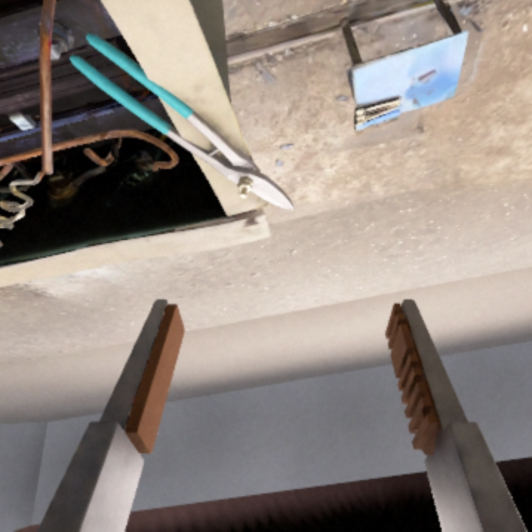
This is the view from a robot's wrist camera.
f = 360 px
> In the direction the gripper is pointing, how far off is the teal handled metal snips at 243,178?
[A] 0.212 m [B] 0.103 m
A
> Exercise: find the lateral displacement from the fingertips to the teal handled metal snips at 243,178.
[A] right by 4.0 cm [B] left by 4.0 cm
B
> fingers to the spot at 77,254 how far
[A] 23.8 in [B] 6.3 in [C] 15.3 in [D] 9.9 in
C
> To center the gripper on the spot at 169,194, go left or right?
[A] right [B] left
B
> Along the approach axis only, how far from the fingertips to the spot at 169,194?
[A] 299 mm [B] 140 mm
A
